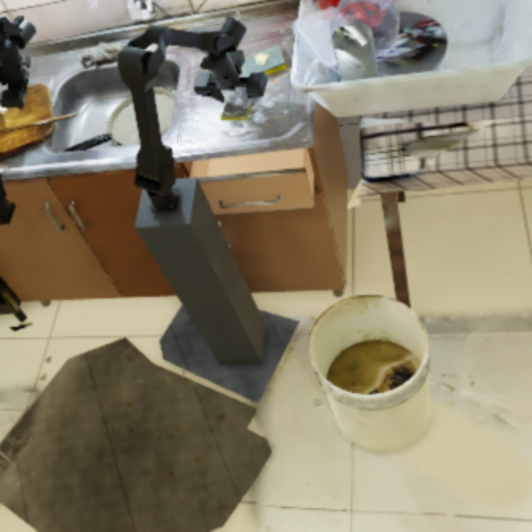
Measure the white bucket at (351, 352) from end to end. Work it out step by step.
Real size ≈ 44.2 cm
Opposite edges: (367, 295), (371, 451)
Size in pixels = √((371 - 367)² + (451 - 295)²) = 156 px
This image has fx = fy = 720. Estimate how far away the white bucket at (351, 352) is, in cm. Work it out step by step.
Depth = focal length · real size / size in pixels = 720 · 44.2 / 156 = 204.0 cm
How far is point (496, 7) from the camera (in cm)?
181.2
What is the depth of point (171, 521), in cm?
203.0
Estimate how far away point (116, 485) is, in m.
2.152
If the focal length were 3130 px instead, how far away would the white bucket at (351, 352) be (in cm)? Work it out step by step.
Depth = focal length · real size / size in pixels = 3130 · 44.2 / 156 = 886.8 cm
